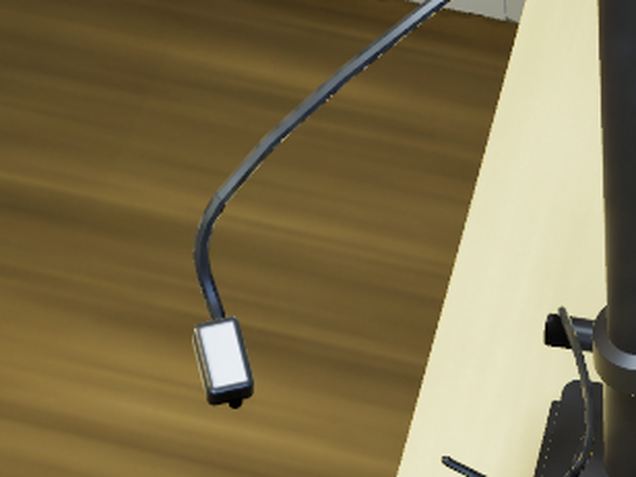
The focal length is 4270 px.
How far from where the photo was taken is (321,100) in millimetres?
1537

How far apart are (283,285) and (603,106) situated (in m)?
1.450

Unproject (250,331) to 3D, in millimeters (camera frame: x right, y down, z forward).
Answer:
(-48, 67, 3060)

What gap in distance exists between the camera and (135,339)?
306.1cm

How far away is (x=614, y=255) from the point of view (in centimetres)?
170.9

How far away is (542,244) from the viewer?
1.918 metres

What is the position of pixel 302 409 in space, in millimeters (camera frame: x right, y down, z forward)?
(-11, 121, 3012)

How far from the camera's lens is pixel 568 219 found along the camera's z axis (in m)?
1.926

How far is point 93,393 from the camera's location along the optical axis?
3032 millimetres

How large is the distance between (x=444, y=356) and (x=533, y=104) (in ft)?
0.489

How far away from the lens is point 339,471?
9.761 feet

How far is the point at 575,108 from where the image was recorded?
1.966 meters

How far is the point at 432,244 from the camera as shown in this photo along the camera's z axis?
3102 millimetres

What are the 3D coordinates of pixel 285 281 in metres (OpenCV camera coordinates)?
(-0.023, 0.031, 3.087)
